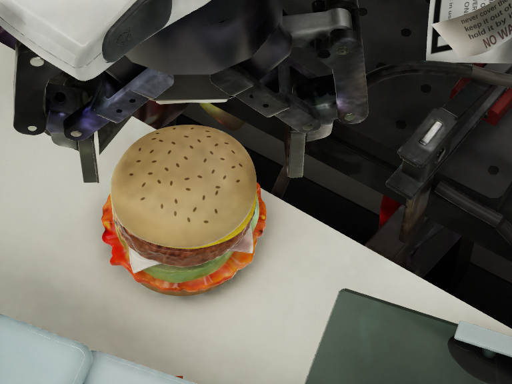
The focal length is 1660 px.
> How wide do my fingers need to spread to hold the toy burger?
80 millimetres
